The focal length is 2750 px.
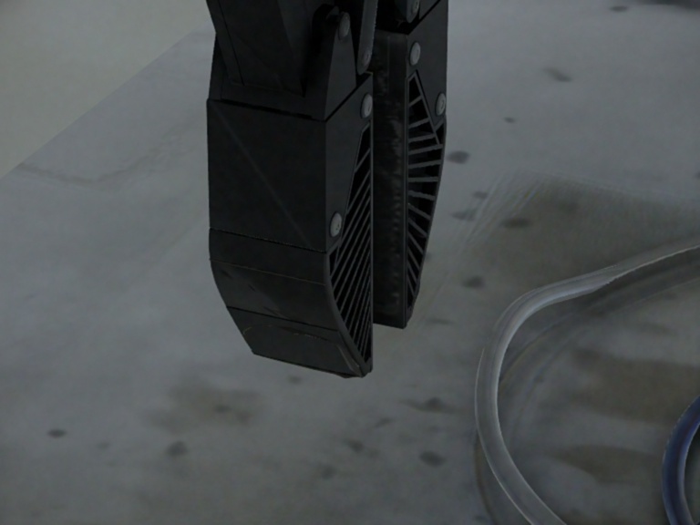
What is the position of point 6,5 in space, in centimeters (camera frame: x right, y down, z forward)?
(-31.7, -23.8, 253.9)

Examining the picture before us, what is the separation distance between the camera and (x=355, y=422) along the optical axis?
25.49 inches

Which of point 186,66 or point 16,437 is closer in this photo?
point 16,437

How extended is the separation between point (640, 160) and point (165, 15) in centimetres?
178.9

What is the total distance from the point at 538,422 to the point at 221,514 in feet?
0.27

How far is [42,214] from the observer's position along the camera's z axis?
2.408 feet

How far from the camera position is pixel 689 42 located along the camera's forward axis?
0.82m

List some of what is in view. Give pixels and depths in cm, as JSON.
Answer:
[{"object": "blue cable", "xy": [674, 514], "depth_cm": 60.9}]

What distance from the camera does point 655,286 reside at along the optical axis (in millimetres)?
702

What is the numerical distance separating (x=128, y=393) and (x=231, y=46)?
160mm

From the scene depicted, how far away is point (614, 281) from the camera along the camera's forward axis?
0.70 m

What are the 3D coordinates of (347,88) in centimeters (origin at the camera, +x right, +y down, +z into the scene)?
(0.0, -3.4, 53.2)

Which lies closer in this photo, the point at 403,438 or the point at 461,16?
the point at 403,438

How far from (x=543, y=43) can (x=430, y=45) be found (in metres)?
0.26

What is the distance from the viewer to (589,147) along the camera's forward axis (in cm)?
76.7

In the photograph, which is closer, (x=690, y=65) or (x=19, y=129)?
(x=690, y=65)

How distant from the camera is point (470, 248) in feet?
2.36

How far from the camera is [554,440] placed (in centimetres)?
64.1
